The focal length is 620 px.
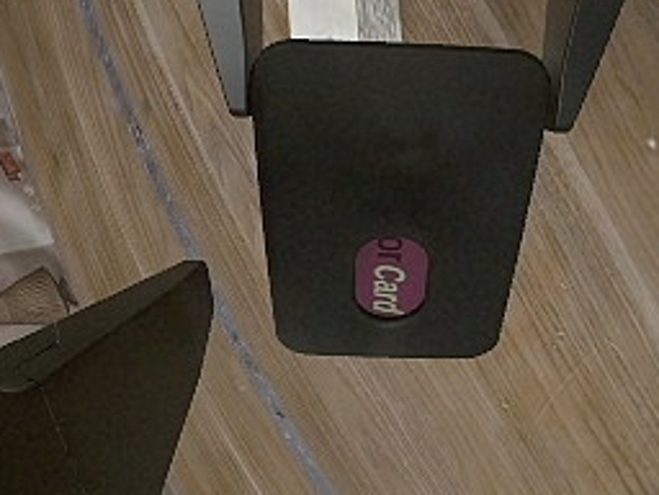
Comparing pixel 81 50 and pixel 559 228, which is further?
pixel 81 50

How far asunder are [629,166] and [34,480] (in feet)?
1.131

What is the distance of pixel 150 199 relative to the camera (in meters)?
0.609

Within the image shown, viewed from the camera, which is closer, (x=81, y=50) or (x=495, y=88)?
(x=495, y=88)

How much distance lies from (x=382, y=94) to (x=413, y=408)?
1.268ft

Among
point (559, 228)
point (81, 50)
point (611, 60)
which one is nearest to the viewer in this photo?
point (611, 60)

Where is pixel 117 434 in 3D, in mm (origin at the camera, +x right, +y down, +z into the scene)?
(-29, 25, 79)

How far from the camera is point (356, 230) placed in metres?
0.151

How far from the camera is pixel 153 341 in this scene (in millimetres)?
89

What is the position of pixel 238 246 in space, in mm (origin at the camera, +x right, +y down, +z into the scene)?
(-80, 0, 544)

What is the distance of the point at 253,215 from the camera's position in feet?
1.714

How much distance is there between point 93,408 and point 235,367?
0.532 m

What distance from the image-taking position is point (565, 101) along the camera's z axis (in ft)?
0.389

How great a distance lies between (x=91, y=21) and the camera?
0.611 metres

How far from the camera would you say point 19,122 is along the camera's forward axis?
766 millimetres

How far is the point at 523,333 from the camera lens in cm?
40.0

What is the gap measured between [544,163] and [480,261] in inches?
9.12
